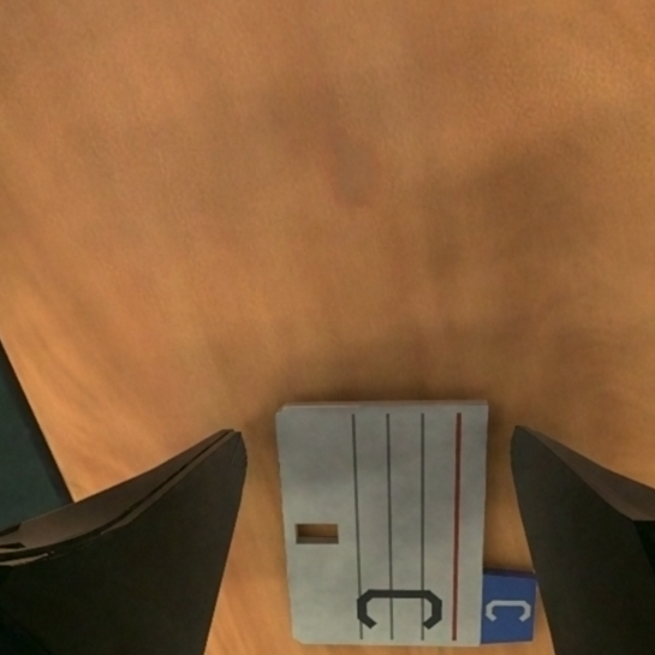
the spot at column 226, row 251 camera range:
148mm
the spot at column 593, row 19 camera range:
126mm
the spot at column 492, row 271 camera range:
142mm
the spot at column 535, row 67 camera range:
129mm
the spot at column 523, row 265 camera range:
141mm
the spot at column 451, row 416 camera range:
148mm
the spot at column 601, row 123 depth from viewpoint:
131mm
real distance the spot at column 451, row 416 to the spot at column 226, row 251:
79mm
